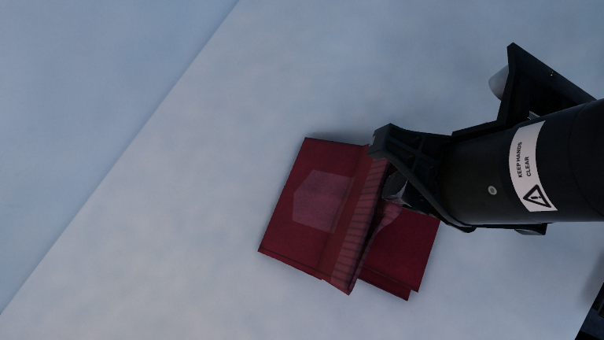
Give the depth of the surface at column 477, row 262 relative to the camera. about 407 mm
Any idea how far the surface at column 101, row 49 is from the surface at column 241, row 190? about 243 mm
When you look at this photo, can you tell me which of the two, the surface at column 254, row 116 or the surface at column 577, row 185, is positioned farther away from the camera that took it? the surface at column 254, row 116
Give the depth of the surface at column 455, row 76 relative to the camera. about 482 mm
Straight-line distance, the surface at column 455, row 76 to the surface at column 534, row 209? about 325 mm
